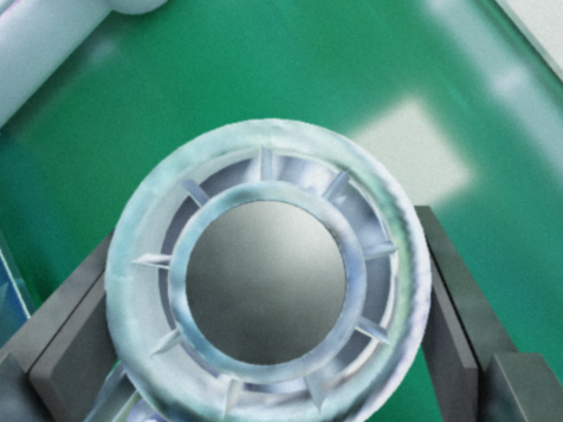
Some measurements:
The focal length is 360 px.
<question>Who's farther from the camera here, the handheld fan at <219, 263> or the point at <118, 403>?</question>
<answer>Probably the point at <118, 403>.</answer>
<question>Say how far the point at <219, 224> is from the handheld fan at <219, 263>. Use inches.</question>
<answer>approx 0.3 inches</answer>
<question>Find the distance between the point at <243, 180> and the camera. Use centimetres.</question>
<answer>Roughly 7.8 centimetres.</answer>
